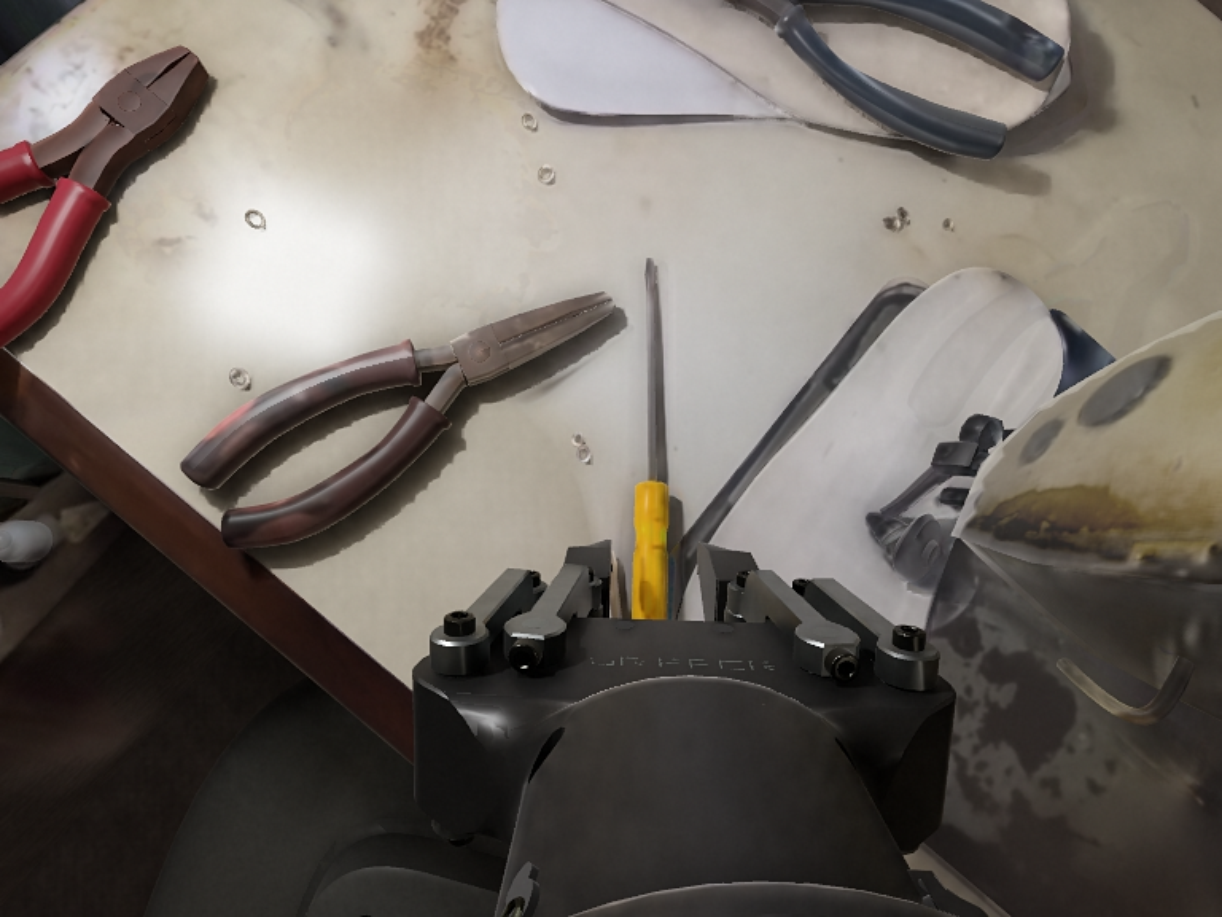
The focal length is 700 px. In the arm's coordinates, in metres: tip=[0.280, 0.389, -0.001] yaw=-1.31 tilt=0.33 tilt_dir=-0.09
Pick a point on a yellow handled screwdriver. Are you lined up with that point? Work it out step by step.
Yellow handled screwdriver: pixel (648, 596)
Going straight down, the gripper lands at: (645, 550)
Error right in the image ~ 0.001 m
Error up in the image ~ -0.016 m
Image right, in the arm's axes = (cos(yaw), sin(yaw)) = (cos(-1.31), sin(-1.31)) = (0.258, -0.966)
Image up, in the arm's axes = (-sin(yaw), cos(yaw)) = (0.966, 0.258)
Move = error right * image right + error up * image up = 0.001 * (0.258, -0.966) + (-0.016) * (0.966, 0.258) = (-0.015, -0.005) m
Target = tip + move = (0.280, 0.389) + (-0.015, -0.005) = (0.265, 0.384) m
Distance to move = sqrt((-0.015)**2 + (-0.005)**2) = 0.016 m
Lined up (within 0.02 m)? 0.016 < 0.02, so yes
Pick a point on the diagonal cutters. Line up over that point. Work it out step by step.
Diagonal cutters: pixel (965, 128)
Going straight down, the gripper lands at: (645, 550)
Error right in the image ~ 0.121 m
Error up in the image ~ 0.171 m
Image right, in the arm's axes = (cos(yaw), sin(yaw)) = (cos(-1.31), sin(-1.31)) = (0.258, -0.966)
Image up, in the arm's axes = (-sin(yaw), cos(yaw)) = (0.966, 0.258)
Move = error right * image right + error up * image up = 0.121 * (0.258, -0.966) + 0.171 * (0.966, 0.258) = (0.196, -0.073) m
Target = tip + move = (0.280, 0.389) + (0.196, -0.073) = (0.476, 0.316) m
Distance to move = sqrt(0.196**2 + (-0.073)**2) = 0.209 m
Already lined up (within 0.02 m)? 0.209 >= 0.02, so no
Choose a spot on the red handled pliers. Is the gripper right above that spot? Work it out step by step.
Red handled pliers: pixel (96, 142)
Going straight down, the gripper lands at: (645, 550)
Error right in the image ~ -0.204 m
Error up in the image ~ 0.138 m
Image right, in the arm's axes = (cos(yaw), sin(yaw)) = (cos(-1.31), sin(-1.31)) = (0.258, -0.966)
Image up, in the arm's axes = (-sin(yaw), cos(yaw)) = (0.966, 0.258)
Move = error right * image right + error up * image up = -0.204 * (0.258, -0.966) + 0.138 * (0.966, 0.258) = (0.081, 0.233) m
Target = tip + move = (0.280, 0.389) + (0.081, 0.233) = (0.361, 0.622) m
Distance to move = sqrt(0.081**2 + 0.233**2) = 0.247 m
Lined up (within 0.02 m)? 0.247 >= 0.02, so no
